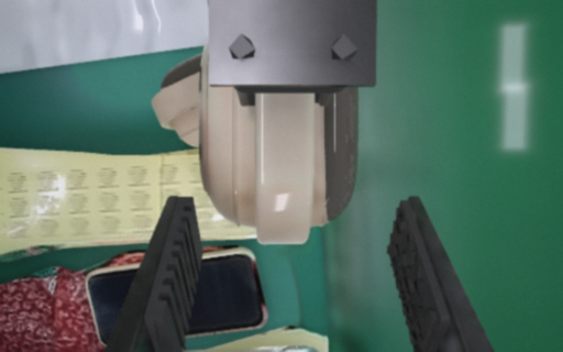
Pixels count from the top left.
Is it the case that the yellow sheet at x=296, y=338 is closer to the camera than the point at x=417, y=350? Reply YES or NO.
NO

How far into the scene is the point at x=158, y=8, counting from the camera? Tell me briefly.
397 mm.

Please determine whether the point at x=423, y=248 is closer to the camera than the point at x=341, y=202. Reply YES or NO.
YES

hey which is further back, the point at x=178, y=278 or the point at x=0, y=69
Answer in a sentence.
I think the point at x=0, y=69.

What depth would a depth sensor at the camera report for the point at x=279, y=25? Tell me briefly.
Close to 66 mm.

